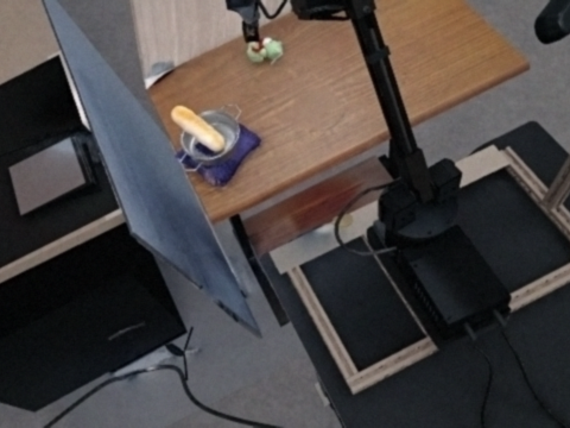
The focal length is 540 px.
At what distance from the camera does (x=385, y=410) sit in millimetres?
739

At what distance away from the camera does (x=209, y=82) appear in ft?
3.286

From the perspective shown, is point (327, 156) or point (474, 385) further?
point (327, 156)

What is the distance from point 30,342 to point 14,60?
0.606 meters

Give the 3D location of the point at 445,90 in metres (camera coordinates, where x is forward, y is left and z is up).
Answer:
(0.926, -0.269, 0.206)

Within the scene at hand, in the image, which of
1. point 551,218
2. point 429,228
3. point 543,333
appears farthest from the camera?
point 551,218

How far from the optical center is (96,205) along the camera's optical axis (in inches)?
34.86

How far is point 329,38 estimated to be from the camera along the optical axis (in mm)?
1015

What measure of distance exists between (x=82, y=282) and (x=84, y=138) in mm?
332

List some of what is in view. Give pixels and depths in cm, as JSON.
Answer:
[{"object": "baguette", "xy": [187, 125], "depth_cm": 87.0}, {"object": "green plush toy", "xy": [270, 49], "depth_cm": 98.4}, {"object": "purple folded towel", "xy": [227, 172], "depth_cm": 87.5}, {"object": "flat square slab", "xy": [74, 176], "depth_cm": 89.9}, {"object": "silver metal pot", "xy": [225, 126], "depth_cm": 91.8}]

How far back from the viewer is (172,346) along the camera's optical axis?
148.9cm

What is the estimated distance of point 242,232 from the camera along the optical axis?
4.673ft

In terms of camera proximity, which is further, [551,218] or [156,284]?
[156,284]

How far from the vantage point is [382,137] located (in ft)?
2.959

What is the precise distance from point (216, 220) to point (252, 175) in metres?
0.097

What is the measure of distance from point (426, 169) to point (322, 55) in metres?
0.421

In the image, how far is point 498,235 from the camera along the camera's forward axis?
0.838 metres

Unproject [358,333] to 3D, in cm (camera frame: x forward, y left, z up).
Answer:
(79.2, -10.5, -17.3)
